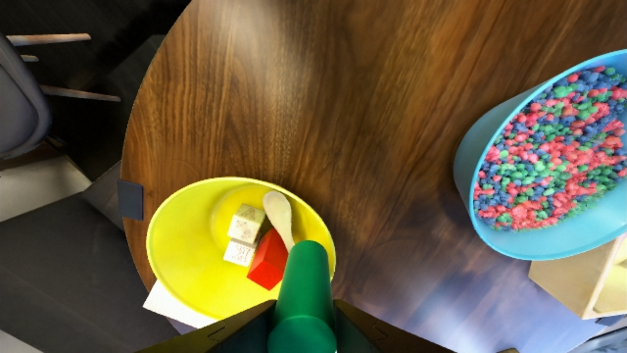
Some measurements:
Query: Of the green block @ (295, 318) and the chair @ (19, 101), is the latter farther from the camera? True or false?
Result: True
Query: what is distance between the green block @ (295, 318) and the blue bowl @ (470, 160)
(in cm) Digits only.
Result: 18.1
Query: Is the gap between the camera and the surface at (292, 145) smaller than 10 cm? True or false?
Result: False
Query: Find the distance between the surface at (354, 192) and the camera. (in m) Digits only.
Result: 0.229
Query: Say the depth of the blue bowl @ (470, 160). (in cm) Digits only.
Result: 16.4
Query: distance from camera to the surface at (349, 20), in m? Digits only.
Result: 0.169
